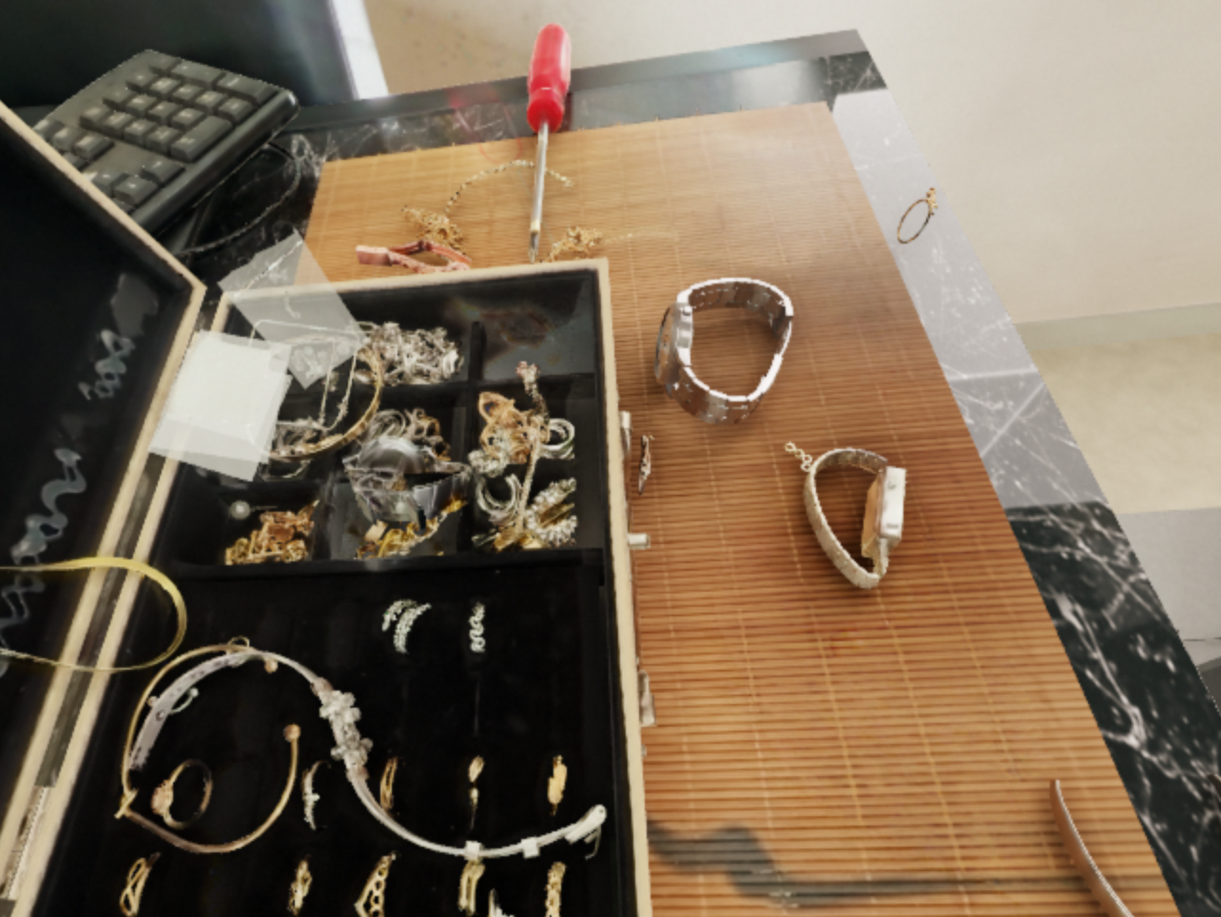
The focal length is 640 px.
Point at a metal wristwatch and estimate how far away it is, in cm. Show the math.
Pixel: (771, 305)
Edge pixels: (659, 327), (779, 367)
Size in the image = √((779 - 659)² + (367 - 327)²) = 126 px
True size ≈ 5.6 cm
Depth = focal length · true size / size in the image = 640 · 5.6 / 126 = 28.4 cm
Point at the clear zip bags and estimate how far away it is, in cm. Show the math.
Pixel: (299, 312)
Edge pixels: (262, 334), (331, 285)
Size in the image = √((331 - 262)² + (334 - 285)²) = 85 px
True size ≈ 3.7 cm
Depth = focal length · true size / size in the image = 640 · 3.7 / 85 = 27.9 cm
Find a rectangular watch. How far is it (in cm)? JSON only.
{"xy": [873, 545], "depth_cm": 23.2}
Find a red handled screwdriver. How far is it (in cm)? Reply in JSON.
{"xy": [544, 56], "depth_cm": 39.8}
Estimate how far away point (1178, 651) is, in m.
0.217
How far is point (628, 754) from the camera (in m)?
0.181
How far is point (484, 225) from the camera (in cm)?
36.1
